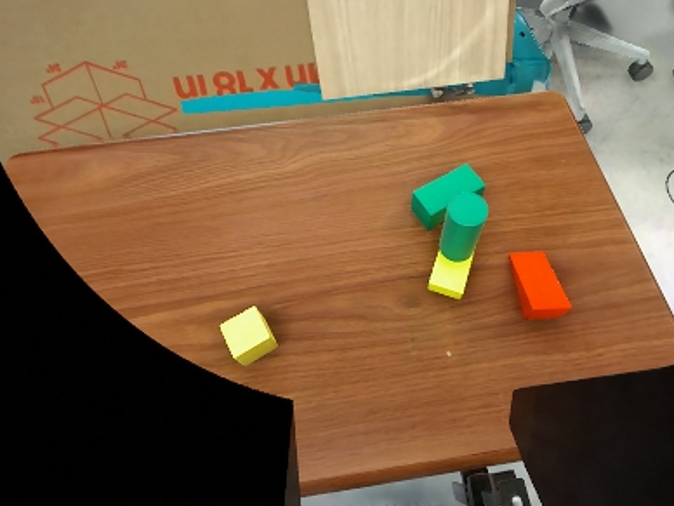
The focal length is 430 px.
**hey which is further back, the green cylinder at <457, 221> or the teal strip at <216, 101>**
teal strip

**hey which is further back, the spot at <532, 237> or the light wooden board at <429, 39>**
light wooden board at <429, 39>

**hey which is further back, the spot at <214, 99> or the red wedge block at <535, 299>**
spot at <214, 99>

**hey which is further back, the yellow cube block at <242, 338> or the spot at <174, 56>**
spot at <174, 56>

